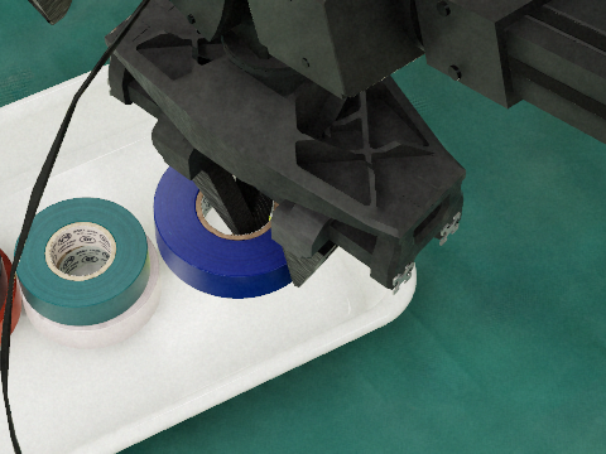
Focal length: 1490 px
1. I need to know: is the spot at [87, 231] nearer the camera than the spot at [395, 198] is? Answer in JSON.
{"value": false}
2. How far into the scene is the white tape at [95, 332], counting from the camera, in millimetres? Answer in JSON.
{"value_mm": 777}
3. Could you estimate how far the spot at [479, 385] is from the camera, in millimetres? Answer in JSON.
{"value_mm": 781}
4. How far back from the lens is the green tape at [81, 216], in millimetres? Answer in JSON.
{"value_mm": 793}
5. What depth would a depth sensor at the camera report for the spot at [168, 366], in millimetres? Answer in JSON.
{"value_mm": 785}
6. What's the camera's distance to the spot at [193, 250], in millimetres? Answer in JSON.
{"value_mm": 644}
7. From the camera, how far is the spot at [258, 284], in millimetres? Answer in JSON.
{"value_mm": 645}
